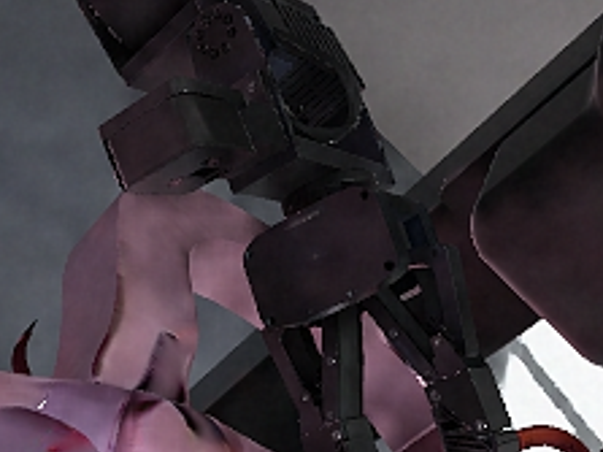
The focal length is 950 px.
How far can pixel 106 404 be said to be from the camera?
53.1 cm

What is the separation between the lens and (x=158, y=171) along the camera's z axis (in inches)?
14.68

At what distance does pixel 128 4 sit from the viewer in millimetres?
520

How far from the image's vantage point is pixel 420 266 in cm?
44.6

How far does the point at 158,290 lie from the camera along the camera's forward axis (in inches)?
24.83

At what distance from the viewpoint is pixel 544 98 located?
73.9 cm

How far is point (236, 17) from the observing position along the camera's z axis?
1.484 feet

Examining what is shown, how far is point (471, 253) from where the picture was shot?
85.9 cm

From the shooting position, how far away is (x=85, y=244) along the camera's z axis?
0.69 meters
